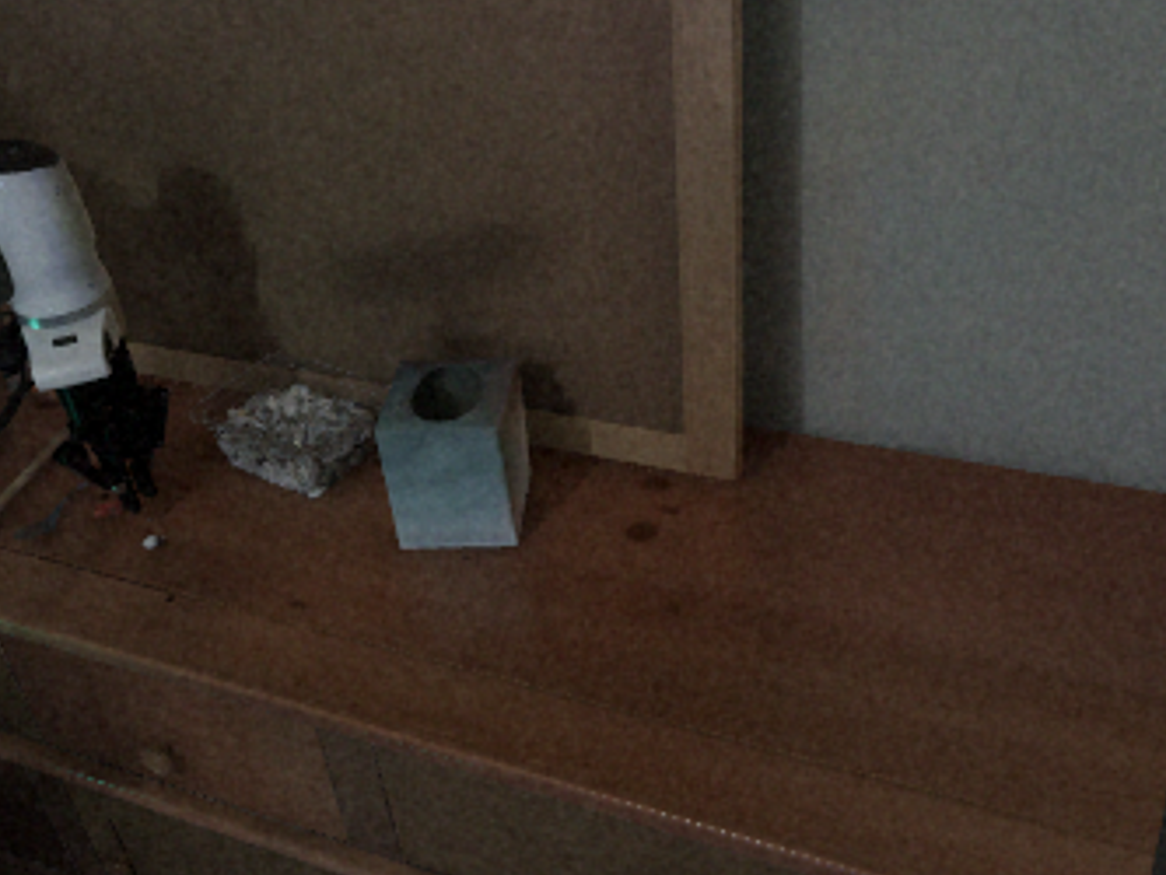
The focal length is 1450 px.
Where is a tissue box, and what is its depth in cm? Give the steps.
Position in the image: (435, 470)
Opposite edges: (446, 357), (460, 549)
Span in pixels = √((460 − 446)² + (549 − 357)²) = 193 px
Physical span ≈ 17.7 cm
Distance = focal length × physical span / span in pixels = 1450 × 17.7 / 193 = 133.0 cm
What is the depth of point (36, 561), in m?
1.415
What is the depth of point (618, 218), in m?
1.234
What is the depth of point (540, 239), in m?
1.285
